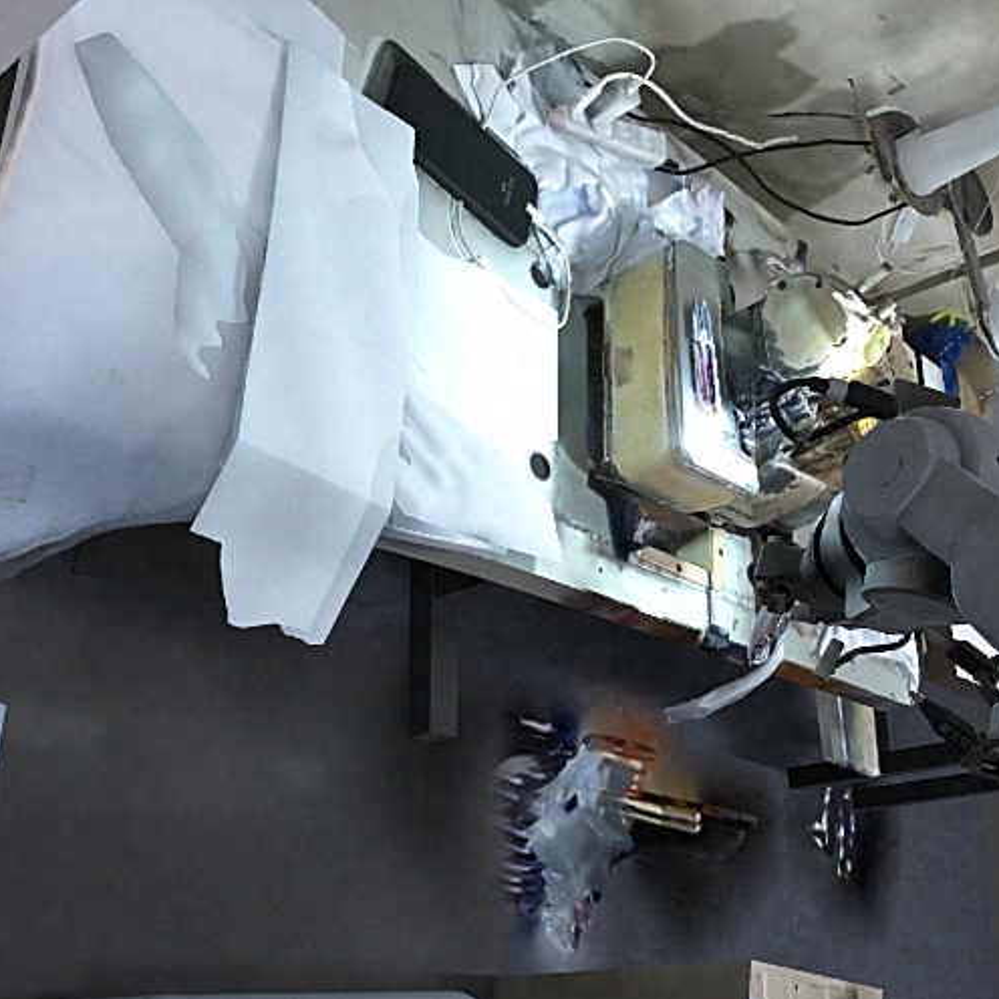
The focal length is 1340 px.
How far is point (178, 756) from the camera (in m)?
1.57
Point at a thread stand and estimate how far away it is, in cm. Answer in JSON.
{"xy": [885, 129], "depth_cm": 130.2}
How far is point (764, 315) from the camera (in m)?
1.14
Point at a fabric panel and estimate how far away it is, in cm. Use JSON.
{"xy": [220, 266], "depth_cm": 86.2}
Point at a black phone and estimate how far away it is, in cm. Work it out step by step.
Location: (460, 146)
Edge pixels: (386, 87), (531, 222)
Span in the image = sqrt((531 - 386)^2 + (222 - 87)^2) = 198 px
Actual span ≈ 16.5 cm
Distance = focal length * actual span / span in the image = 1340 * 16.5 / 198 = 111.7 cm
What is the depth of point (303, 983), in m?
1.62
